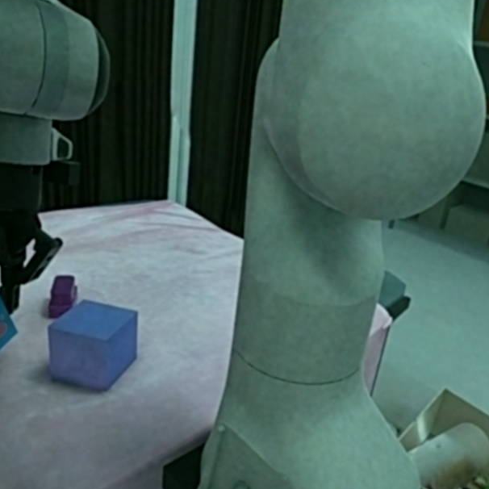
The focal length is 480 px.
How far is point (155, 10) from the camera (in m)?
1.160
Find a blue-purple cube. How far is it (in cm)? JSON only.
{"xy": [104, 341], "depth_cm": 51.2}
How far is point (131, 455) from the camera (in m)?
0.464
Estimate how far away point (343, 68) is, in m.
0.206
